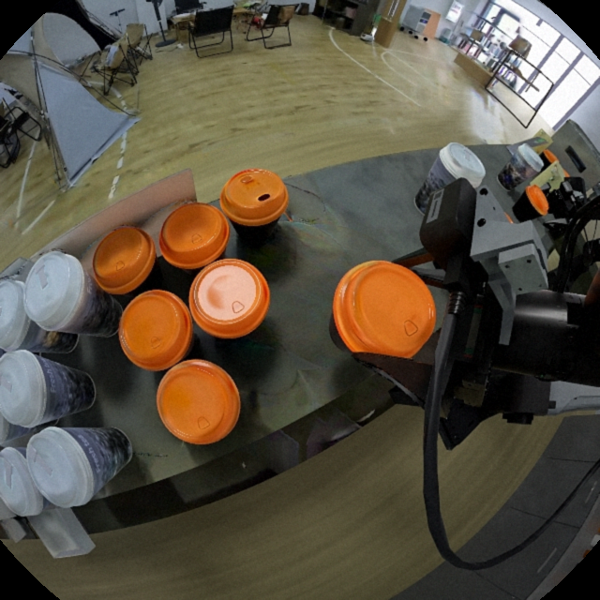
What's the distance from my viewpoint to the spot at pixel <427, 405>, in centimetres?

8.3

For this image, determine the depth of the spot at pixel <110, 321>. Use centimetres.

28.5

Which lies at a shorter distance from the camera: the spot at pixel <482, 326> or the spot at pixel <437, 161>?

spot at pixel <482, 326>

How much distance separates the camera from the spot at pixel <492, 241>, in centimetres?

8.1

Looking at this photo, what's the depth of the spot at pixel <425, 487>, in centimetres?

7.3

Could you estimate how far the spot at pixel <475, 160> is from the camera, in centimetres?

33.5

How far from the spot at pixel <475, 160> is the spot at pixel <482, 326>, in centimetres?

38.3

